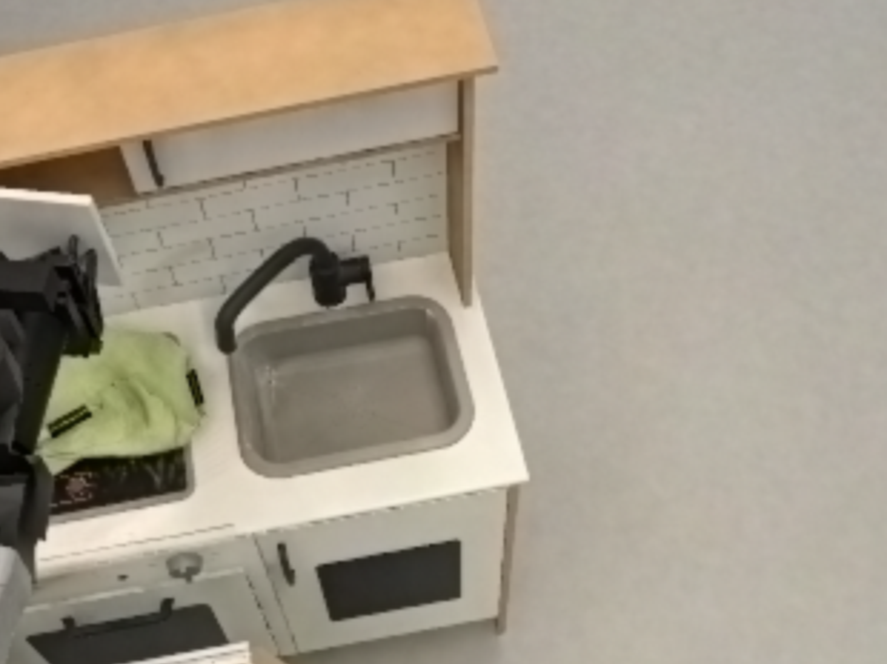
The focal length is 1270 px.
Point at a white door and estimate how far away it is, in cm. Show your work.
Location: (413, 582)
Edge pixels: (277, 593), (503, 550)
Size in the image = √((503 - 277)² + (593 - 550)²) = 230 px
Physical size ≈ 25.6 cm
Distance = focal length × physical size / size in the image = 1270 × 25.6 / 230 = 141.4 cm
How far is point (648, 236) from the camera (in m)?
2.01
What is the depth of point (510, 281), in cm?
199.4
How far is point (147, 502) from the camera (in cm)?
129.1
